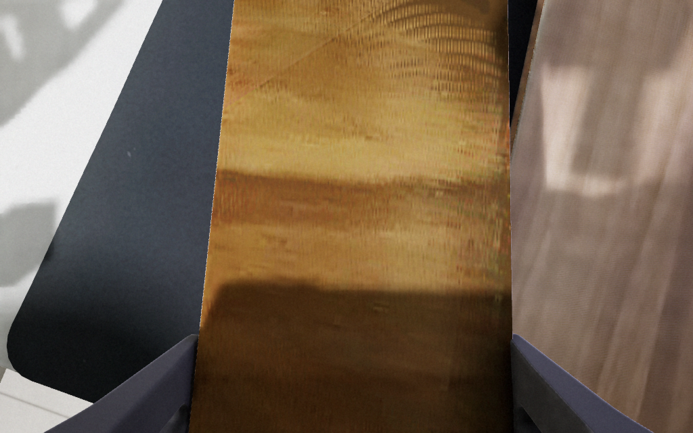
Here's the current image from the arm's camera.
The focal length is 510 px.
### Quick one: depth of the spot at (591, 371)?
~193 millimeters

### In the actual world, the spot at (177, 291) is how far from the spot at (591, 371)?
~179 millimeters

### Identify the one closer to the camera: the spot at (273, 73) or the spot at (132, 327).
the spot at (273, 73)

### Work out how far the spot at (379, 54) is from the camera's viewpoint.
~118 millimeters

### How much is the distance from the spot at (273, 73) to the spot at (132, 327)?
~165 millimeters

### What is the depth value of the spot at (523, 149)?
~193 millimeters

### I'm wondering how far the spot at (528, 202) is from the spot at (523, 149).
~20 millimeters

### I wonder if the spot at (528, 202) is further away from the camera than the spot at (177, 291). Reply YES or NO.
NO

